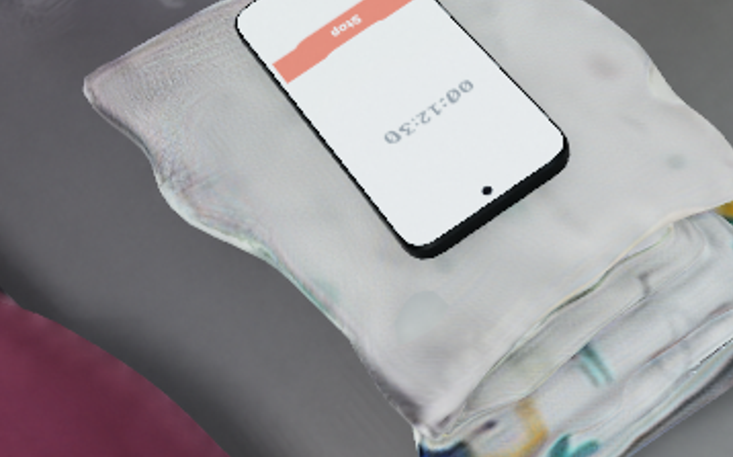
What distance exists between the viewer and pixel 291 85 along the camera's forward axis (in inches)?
23.71

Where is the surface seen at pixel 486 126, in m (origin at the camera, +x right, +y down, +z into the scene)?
(0.043, -0.037, 0.559)

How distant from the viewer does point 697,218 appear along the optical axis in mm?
557

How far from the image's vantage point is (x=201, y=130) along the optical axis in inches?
24.45

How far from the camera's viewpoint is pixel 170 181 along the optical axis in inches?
24.70

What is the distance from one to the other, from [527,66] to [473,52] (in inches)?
0.82

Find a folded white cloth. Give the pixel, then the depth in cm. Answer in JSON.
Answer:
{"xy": [545, 244], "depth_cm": 53.6}

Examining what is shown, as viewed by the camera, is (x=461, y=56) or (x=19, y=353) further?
(x=461, y=56)

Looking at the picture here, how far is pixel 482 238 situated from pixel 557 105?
0.058 m

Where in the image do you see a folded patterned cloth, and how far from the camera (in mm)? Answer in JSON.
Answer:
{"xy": [508, 445], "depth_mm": 536}

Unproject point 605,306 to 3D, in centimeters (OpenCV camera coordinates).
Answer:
(8.3, 2.7, 53.7)

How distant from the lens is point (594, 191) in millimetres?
542

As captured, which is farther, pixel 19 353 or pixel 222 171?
pixel 222 171

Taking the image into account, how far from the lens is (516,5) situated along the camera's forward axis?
0.594 metres

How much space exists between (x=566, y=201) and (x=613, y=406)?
0.074m

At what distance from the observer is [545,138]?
54.7cm

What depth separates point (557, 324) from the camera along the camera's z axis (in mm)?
542

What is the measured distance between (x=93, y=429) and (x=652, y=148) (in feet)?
0.707

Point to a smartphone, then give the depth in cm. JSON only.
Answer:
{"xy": [426, 72], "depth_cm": 58.3}
